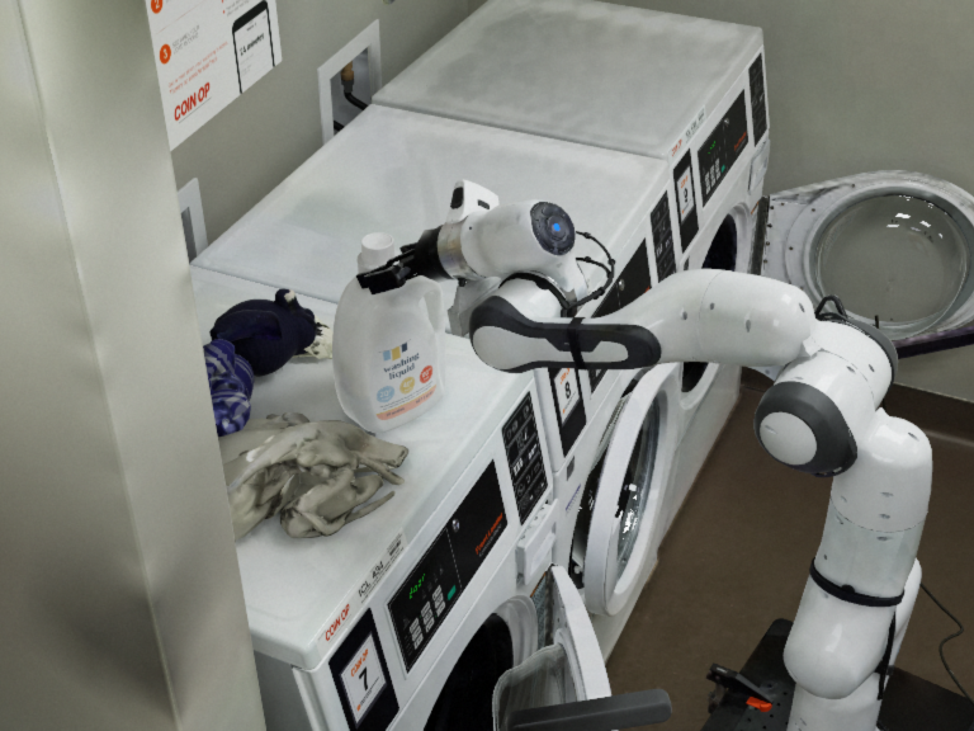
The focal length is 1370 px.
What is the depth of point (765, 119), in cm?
328.8
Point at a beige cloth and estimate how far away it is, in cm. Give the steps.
Pixel: (254, 482)
Opposite edges: (313, 422), (316, 536)
Size in pixels = √((316 - 313)² + (536 - 422)²) = 114 px
Real size ≈ 15.5 cm
Depth = focal length × real size / size in pixels = 1370 × 15.5 / 114 = 186.3 cm
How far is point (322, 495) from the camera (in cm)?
185.1
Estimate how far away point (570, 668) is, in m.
2.140
